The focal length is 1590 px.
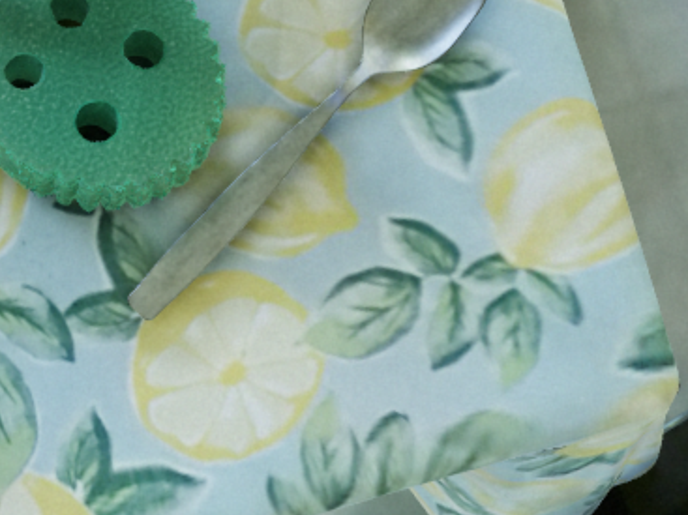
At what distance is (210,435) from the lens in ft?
2.080

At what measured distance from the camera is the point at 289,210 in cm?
65.4

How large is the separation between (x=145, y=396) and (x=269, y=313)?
0.197 feet

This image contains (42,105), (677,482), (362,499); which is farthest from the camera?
(677,482)

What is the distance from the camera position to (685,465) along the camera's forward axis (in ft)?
4.426

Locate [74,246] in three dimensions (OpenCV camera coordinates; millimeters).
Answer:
(-108, -4, 636)

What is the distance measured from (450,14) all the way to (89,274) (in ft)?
0.610

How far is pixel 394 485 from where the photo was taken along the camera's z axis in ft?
2.124

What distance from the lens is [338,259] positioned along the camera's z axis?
655mm

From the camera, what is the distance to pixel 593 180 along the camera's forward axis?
2.229ft

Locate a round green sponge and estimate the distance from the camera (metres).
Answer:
(152, 150), 0.609 metres

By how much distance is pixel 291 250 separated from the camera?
0.652 meters

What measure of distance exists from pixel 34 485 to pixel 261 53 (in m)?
0.199

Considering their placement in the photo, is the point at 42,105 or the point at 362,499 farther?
the point at 362,499

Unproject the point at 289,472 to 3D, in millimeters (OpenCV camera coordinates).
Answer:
(-22, 86, 637)

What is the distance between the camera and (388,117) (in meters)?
0.668

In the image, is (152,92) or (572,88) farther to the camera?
(572,88)

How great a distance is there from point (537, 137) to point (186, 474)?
204 millimetres

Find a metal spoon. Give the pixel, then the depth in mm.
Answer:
(405, 19), 672 mm
